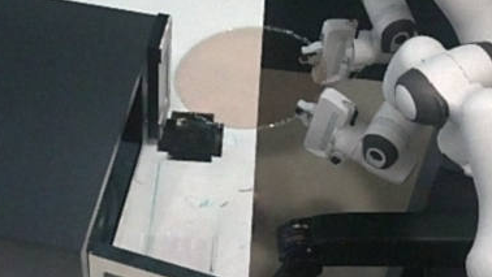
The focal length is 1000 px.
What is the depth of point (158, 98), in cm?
214.7
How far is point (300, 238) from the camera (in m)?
2.392
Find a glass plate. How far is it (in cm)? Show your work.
Location: (240, 85)
Edge pixels: (173, 78), (326, 78)
Apparent size = 326 - 173 = 153 px
Physical size ≈ 36.6 cm
Depth = focal length × physical size / apparent size = 1000 × 36.6 / 153 = 239.2 cm
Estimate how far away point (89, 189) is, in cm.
179.2
